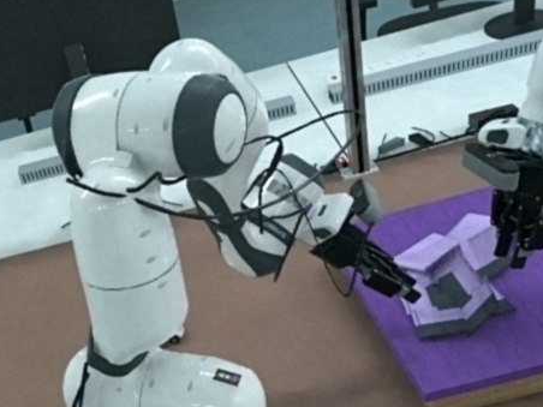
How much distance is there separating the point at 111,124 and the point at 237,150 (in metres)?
0.131

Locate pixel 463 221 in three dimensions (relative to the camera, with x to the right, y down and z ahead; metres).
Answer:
(0.346, 0.040, 1.662)

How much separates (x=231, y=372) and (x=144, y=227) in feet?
0.694

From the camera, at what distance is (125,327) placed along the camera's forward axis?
85.0cm

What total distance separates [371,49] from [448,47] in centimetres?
21.8

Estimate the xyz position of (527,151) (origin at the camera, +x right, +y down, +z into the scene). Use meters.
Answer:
(0.361, -0.069, 1.329)

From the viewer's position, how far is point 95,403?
0.928m

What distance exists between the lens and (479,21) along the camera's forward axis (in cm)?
270.3

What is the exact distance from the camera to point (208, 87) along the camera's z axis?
81.9cm

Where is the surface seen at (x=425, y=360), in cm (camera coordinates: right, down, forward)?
(23.7, 25.4, 136.5)

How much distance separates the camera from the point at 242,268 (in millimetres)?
1199

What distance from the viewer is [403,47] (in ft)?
8.656

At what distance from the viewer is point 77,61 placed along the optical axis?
90.86 inches

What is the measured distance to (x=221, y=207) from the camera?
1.064m

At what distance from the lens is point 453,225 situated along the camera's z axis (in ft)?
5.483
